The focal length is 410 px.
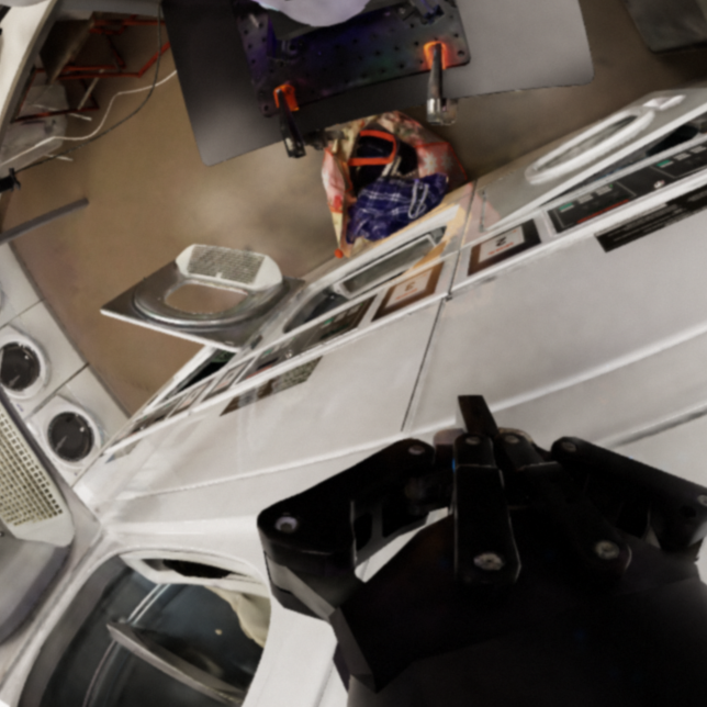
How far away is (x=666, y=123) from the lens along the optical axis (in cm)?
47.4

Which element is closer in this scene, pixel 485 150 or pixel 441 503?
pixel 441 503

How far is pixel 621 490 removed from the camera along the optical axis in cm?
9.6

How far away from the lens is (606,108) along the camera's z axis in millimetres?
1100

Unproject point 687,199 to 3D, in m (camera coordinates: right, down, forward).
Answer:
(0.382, -0.175, 0.334)

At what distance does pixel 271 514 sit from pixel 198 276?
1.44 meters

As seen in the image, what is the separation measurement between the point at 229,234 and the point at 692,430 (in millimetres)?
2022

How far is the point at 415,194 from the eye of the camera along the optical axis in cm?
126.3

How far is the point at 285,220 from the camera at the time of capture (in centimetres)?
177.7

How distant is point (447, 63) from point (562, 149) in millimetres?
593

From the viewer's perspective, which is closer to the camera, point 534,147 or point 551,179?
point 551,179

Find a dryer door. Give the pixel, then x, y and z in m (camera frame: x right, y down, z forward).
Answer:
[636, 122], at (0.540, -0.445, 0.564)

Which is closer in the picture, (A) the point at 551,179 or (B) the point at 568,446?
(B) the point at 568,446

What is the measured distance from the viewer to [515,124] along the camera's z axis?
4.140ft

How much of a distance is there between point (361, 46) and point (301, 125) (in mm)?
145

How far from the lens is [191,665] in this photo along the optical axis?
0.63 meters

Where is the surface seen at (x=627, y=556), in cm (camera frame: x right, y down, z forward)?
(5.4, 4.1, 6.2)

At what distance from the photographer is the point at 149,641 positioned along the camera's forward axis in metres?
0.58

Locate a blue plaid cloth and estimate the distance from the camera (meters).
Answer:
[379, 210], 1.284 meters
